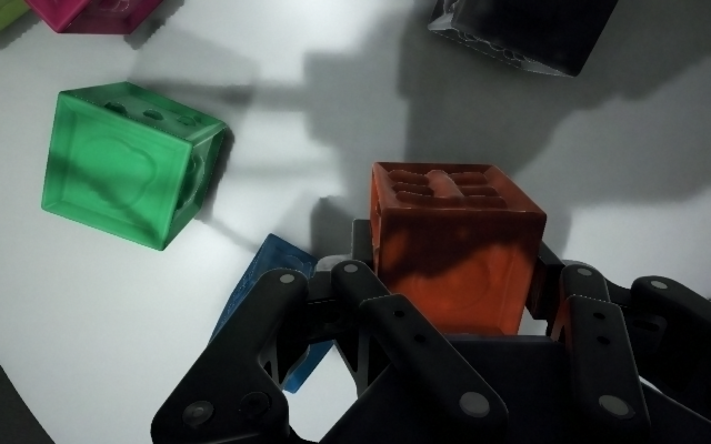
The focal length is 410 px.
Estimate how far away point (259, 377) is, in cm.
8.1
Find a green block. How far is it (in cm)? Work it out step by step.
Pixel: (96, 164)
Endpoints: (52, 134), (206, 188)
Apparent span = √((206 − 52)² + (188 − 134)²) = 163 px
Real span ≈ 7.4 cm
Distance from the camera = focal length × real span ÷ apparent span = 410 × 7.4 ÷ 163 = 18.6 cm
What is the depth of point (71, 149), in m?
0.170
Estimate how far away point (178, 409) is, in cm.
7.4
